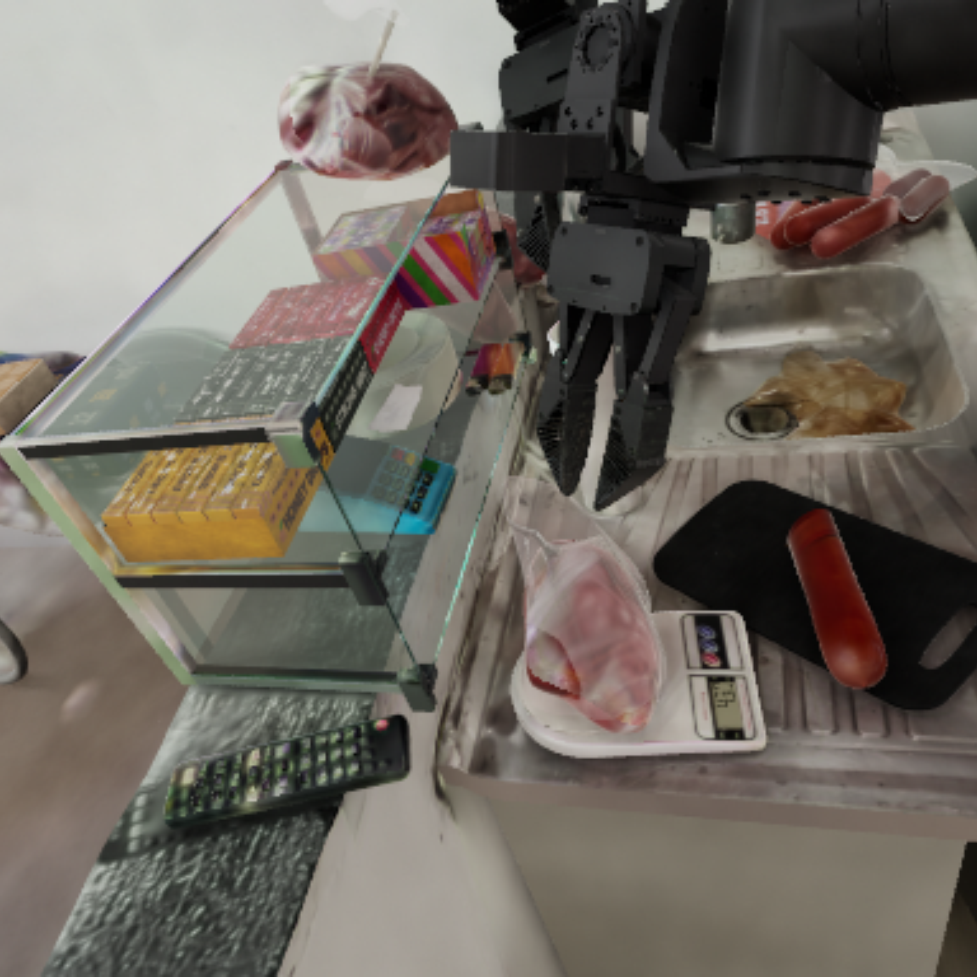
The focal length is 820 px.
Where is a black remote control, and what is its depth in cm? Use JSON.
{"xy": [304, 767], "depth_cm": 53.8}
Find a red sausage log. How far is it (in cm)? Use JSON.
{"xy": [815, 548], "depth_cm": 73.2}
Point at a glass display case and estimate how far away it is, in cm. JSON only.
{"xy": [202, 538], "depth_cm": 50.9}
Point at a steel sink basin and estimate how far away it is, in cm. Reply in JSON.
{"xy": [896, 309], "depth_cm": 116.0}
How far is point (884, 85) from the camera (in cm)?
35.2
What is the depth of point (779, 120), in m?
0.370
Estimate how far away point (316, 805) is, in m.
0.530
